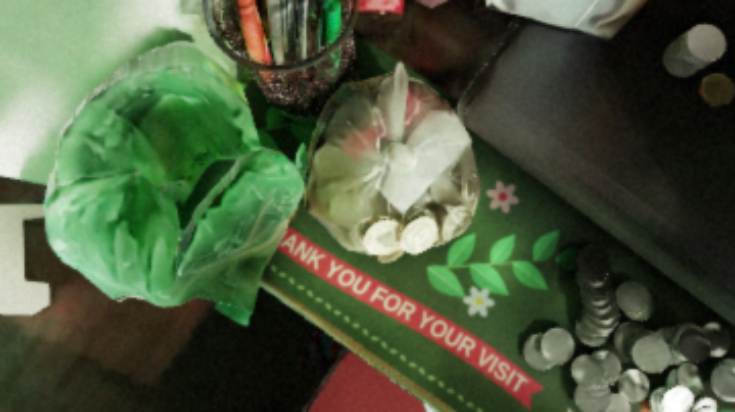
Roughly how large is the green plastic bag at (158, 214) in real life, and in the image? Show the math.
Physical size ≈ 12.9 cm
Opposite edges: (123, 299), (221, 67)
Apparent size = √((221 - 123)² + (299 - 67)²) = 252 px
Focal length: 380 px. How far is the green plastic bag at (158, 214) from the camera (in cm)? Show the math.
Distance from the camera = focal length × physical size / apparent size = 380 × 12.9 / 252 = 19.5 cm
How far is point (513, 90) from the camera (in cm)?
26.2
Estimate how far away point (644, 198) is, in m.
0.255
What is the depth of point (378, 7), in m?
0.269
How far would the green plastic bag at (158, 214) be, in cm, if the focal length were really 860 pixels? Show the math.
Distance from the camera = focal length × physical size / apparent size = 860 × 12.9 / 252 = 44.0 cm
